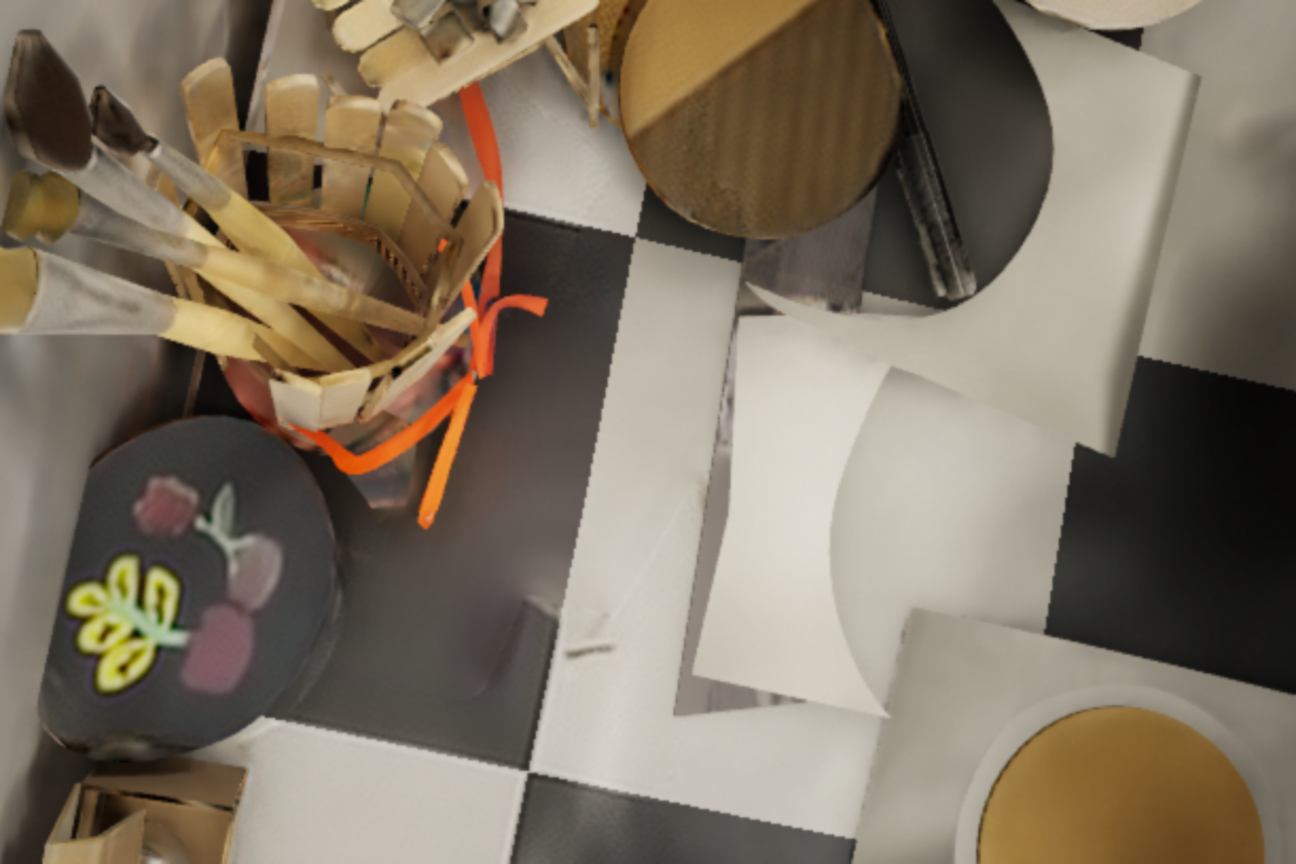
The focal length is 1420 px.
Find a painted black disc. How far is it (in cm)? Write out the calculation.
Position in the image: (136, 630)
Endpoints: (160, 757), (235, 419)
Apparent size = sqrt((235 - 160)**2 + (757 - 419)**2) = 346 px
Real size ~ 8.0 cm
Distance = focal length * real size / apparent size = 1420 * 8.0 / 346 = 32.8 cm
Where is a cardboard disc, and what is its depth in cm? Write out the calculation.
Position in the image: (740, 75)
Endpoints: (624, 137), (893, 47)
Apparent size = sqrt((893 - 624)**2 + (137 - 47)**2) = 284 px
Real size ~ 7.5 cm
Distance = focal length * real size / apparent size = 1420 * 7.5 / 284 = 37.5 cm
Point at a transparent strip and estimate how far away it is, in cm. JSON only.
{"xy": [841, 248], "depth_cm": 38.0}
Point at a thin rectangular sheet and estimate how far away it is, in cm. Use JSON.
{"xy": [949, 754], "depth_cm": 37.2}
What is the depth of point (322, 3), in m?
0.320
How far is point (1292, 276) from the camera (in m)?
0.394
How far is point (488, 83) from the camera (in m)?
0.376
